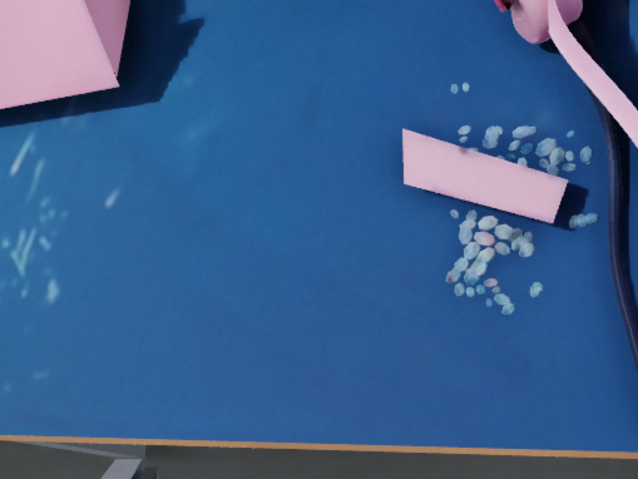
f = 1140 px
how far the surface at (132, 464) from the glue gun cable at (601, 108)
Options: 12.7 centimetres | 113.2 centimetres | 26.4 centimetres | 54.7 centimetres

26.4 centimetres

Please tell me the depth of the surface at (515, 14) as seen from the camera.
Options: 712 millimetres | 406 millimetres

406 millimetres

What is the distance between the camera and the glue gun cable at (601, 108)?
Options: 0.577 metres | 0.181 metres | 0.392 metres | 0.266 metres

0.392 metres

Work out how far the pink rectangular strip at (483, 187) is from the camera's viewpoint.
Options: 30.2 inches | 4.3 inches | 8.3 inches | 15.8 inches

15.8 inches

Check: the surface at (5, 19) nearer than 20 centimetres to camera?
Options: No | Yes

No

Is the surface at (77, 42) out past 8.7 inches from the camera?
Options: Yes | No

Yes

